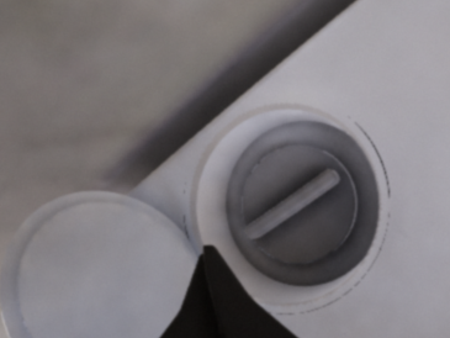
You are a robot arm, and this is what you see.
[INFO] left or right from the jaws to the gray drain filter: Right
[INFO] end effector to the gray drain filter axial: 7.4 centimetres
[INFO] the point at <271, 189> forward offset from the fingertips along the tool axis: 9.6 centimetres
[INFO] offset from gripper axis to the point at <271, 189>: 4.2 centimetres to the right, then 3.7 centimetres down
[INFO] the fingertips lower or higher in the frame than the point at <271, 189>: Lower
